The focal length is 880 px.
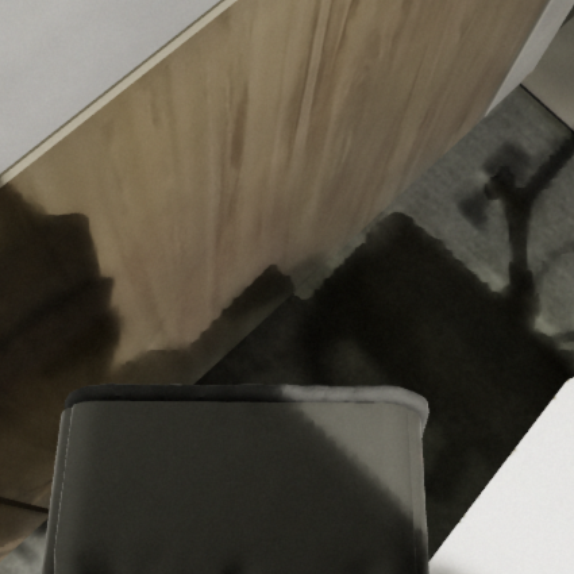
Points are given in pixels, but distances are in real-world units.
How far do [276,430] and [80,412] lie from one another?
27 mm

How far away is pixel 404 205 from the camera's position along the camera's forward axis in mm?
1443

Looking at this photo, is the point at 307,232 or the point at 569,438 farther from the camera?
the point at 307,232

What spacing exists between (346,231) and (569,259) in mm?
386

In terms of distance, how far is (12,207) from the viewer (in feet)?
1.61

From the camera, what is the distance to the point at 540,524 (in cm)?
37.7

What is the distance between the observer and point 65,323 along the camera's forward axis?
701 millimetres

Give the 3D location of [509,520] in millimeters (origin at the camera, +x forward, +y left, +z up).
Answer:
(378, -96, -101)

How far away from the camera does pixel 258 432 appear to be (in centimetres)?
11.6

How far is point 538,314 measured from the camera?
140.3 cm

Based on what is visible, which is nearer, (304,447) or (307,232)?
(304,447)

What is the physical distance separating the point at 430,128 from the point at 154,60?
2.588ft

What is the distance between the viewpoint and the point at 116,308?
0.77m

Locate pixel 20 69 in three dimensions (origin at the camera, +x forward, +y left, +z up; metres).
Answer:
(0.399, 0.121, 0.099)

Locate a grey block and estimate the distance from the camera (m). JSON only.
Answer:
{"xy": [241, 567], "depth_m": 0.107}

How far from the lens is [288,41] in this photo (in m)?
0.61

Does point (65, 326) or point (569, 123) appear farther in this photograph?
point (569, 123)

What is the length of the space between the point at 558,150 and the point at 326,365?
0.55 metres
